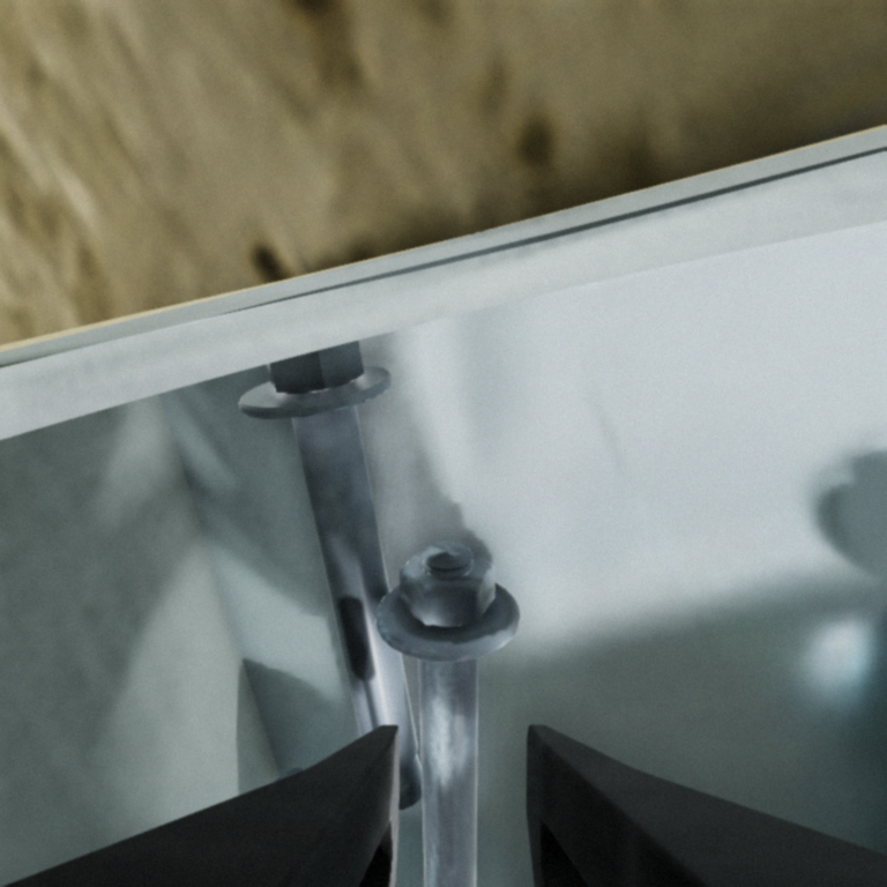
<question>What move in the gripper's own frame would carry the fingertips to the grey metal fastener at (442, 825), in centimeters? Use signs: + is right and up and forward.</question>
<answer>-0.3, -1.8, +1.1</answer>
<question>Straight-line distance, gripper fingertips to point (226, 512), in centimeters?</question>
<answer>5.8</answer>
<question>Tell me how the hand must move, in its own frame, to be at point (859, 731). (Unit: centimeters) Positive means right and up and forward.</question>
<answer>+6.3, +0.2, +0.6</answer>
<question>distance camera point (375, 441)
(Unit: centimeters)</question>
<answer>11.5</answer>
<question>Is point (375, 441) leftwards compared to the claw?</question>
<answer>Yes.</answer>
